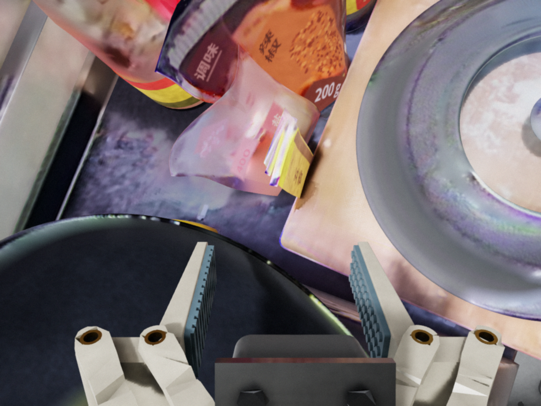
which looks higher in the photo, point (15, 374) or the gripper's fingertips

The gripper's fingertips.

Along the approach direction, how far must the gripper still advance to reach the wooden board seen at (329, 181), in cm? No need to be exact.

24 cm.

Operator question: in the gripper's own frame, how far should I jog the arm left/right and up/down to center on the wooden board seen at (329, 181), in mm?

55 mm to the right, 63 mm down.

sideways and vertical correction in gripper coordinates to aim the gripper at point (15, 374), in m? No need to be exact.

0.19 m to the left, 0.15 m down.

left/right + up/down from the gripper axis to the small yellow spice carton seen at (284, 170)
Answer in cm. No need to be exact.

1 cm to the right, 2 cm down.

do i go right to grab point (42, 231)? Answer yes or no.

No.

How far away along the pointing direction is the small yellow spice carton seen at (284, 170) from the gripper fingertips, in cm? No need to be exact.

17 cm.

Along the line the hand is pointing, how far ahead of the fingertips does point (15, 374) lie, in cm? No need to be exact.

7 cm.

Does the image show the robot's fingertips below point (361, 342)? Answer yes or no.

No.

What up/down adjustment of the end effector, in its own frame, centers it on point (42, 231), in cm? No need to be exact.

2 cm down.

